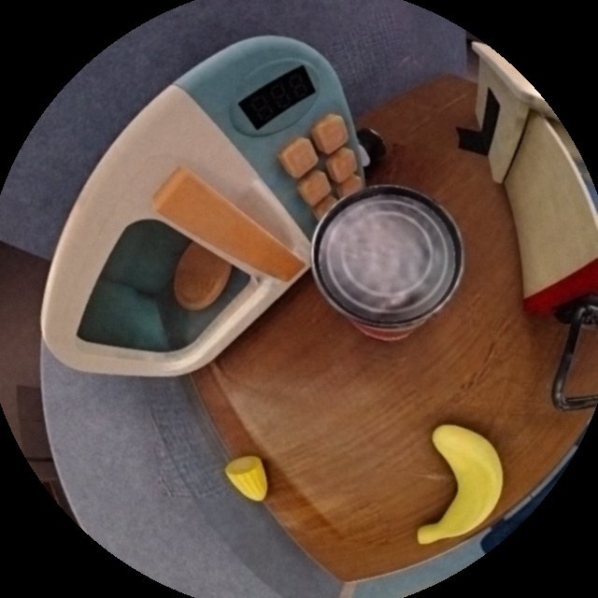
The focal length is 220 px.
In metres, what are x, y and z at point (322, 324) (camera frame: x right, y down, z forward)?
(0.017, 0.019, 0.157)

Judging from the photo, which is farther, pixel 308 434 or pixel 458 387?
pixel 308 434

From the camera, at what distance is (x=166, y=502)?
115mm

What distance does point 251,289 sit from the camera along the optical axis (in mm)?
149

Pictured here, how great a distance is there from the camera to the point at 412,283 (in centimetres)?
6.7

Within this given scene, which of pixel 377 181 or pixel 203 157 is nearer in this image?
pixel 203 157

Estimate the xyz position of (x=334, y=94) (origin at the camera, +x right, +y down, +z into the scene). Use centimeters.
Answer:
(1.6, -9.1, 6.6)

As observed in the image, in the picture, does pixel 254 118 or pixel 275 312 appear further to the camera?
pixel 275 312

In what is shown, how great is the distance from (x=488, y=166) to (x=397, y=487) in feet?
0.929

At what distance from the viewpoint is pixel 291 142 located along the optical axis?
0.253 ft

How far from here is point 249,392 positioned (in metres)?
0.167

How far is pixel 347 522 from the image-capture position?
10.6cm

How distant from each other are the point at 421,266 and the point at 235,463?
187 millimetres

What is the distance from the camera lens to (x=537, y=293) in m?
0.079

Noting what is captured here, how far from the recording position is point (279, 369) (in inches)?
6.37

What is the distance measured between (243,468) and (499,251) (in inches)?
10.09

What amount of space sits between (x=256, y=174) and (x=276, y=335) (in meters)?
0.121

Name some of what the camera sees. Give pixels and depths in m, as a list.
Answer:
- yellow toy banana (463, 450): 0.079 m
